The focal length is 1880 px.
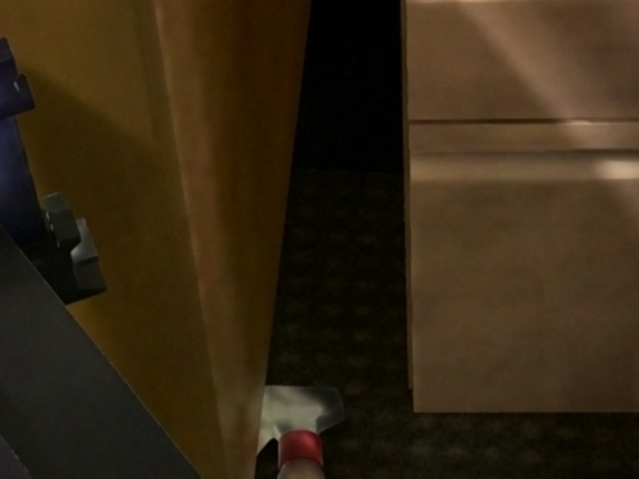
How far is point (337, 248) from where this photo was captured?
5.027ft

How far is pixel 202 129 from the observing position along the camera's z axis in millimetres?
976

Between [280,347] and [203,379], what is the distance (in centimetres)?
44.4

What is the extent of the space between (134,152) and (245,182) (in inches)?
10.85

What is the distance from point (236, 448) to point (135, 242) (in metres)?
0.255

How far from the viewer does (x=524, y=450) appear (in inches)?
55.18

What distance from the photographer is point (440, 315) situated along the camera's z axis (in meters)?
1.233

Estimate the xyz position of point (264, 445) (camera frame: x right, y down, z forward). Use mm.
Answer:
(-41, 152, 1394)

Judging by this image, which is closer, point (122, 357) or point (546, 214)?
point (122, 357)

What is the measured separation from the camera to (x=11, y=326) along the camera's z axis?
56.5 centimetres

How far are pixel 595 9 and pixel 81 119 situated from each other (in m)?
0.306

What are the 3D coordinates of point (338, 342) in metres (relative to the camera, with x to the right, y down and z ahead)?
(0.015, 0.080, 1.473)

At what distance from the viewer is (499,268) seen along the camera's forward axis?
3.915ft

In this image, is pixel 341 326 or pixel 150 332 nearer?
pixel 150 332

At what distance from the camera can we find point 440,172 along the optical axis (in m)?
1.127

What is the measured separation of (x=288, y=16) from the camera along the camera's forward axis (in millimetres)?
1374

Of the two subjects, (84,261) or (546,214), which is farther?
(546,214)

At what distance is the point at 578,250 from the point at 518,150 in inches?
3.65

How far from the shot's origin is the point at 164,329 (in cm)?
98.9

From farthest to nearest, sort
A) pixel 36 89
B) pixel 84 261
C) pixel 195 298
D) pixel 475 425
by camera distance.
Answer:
pixel 475 425
pixel 195 298
pixel 36 89
pixel 84 261

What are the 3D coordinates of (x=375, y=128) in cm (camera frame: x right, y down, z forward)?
(4.8, -9.6, 161.6)

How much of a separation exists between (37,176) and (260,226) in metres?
0.352

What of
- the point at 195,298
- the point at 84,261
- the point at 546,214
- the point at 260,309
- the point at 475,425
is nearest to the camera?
the point at 84,261
